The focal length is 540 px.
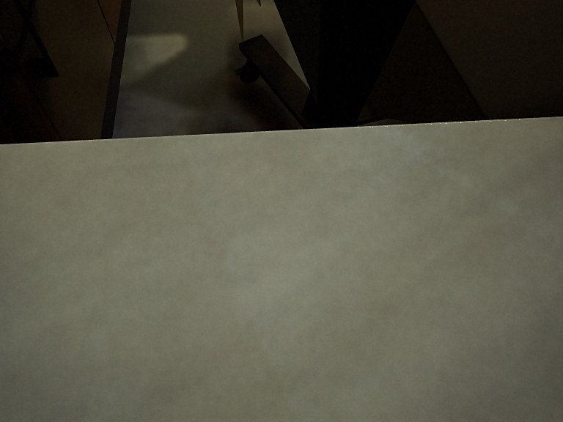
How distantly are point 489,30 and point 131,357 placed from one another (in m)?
1.219

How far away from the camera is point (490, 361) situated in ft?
0.612

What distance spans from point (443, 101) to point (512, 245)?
0.995 meters

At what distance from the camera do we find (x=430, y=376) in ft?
0.605

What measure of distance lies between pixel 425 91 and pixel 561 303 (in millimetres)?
1034

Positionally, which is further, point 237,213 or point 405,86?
point 405,86

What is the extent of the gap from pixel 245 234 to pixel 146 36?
1422 mm

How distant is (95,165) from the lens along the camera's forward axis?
9.11 inches

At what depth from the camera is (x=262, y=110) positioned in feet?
4.459

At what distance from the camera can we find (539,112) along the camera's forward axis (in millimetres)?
1082

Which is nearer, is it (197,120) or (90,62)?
(90,62)

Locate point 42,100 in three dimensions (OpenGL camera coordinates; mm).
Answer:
(-394, 183, -896)

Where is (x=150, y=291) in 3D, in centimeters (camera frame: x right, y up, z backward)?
(-4.9, -3.0, -20.2)

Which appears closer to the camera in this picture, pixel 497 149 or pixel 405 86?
pixel 497 149

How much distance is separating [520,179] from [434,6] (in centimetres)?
115.0

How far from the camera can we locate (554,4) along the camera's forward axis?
1235mm

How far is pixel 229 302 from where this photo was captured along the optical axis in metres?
0.199

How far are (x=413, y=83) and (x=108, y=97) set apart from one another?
714mm

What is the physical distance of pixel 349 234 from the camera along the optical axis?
0.212 meters

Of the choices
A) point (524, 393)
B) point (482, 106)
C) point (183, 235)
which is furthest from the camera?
point (482, 106)

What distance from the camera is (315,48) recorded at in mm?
686

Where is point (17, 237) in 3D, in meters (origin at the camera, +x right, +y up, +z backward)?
(-0.104, -0.011, -0.215)

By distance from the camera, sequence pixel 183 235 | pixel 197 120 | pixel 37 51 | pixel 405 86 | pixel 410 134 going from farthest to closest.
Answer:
pixel 197 120, pixel 405 86, pixel 37 51, pixel 410 134, pixel 183 235
